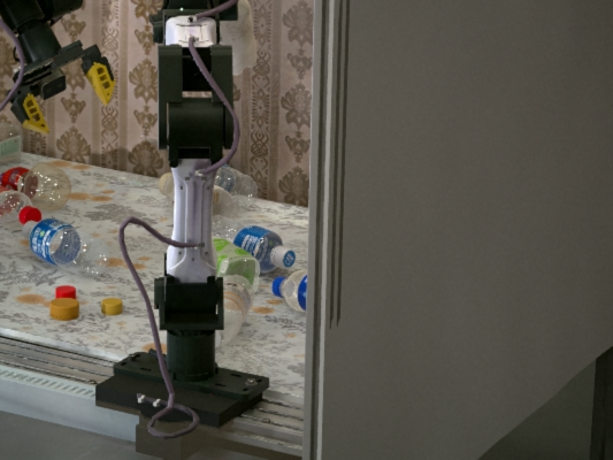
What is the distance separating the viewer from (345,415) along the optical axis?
9.451 ft

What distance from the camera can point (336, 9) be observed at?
268.3 cm

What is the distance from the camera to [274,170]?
13.166 feet

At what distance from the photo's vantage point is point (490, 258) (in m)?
3.211

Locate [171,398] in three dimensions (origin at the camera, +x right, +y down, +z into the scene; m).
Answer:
(-0.167, 0.209, 3.104)

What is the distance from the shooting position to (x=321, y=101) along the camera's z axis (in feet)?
8.974

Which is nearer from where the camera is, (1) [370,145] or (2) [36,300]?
(1) [370,145]

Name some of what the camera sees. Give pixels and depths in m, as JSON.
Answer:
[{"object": "plastic bottle", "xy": [93, 259], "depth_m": 3.627}]

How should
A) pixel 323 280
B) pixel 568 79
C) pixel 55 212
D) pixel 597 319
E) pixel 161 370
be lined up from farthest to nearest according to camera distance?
pixel 55 212 → pixel 597 319 → pixel 568 79 → pixel 161 370 → pixel 323 280

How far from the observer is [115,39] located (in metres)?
4.095

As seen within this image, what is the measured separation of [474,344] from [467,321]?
44 mm

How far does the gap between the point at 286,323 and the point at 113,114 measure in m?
0.791

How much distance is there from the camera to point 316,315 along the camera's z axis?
9.230 feet

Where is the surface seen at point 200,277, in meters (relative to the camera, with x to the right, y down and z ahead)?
(-0.133, 0.060, 3.154)

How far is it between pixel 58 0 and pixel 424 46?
2.966 feet

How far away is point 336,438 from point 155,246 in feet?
3.176

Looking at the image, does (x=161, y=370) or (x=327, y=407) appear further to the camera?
(x=161, y=370)

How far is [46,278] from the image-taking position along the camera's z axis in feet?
11.895
